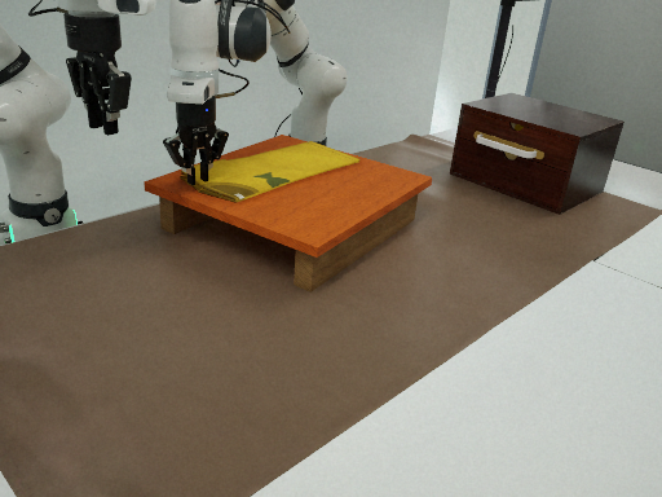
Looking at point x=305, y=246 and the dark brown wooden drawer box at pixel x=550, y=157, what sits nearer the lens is point x=305, y=246.
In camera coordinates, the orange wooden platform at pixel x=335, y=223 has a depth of 116.4 centimeters.
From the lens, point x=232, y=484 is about 74.1 centimeters away.
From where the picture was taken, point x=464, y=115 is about 168.0 centimeters away.
